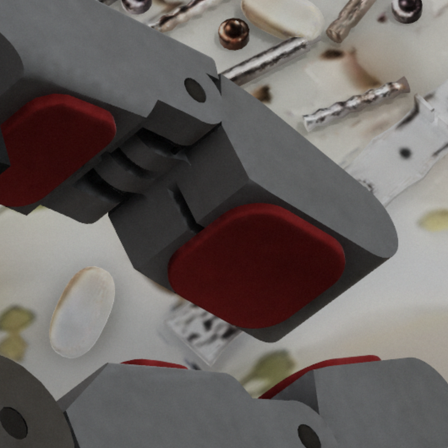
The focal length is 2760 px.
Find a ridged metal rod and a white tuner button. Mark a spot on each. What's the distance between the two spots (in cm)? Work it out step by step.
Ridged metal rod: pixel (338, 109), depth ≈ 65.1 cm
White tuner button: pixel (86, 325), depth ≈ 62.0 cm
Offset in the image plane ≈ 7.5 cm
Depth offset = 65.1 - 62.0 = 3.1 cm
Total distance = √(offset in the image plane² + depth offset²) = √(7.5² + 3.1²) = 8.1 cm
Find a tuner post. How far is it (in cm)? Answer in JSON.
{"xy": [268, 60], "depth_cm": 65.8}
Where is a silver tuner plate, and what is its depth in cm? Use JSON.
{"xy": [401, 161], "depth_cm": 64.5}
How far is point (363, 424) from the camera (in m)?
0.520
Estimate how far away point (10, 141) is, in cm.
51.9
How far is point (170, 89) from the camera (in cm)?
53.8
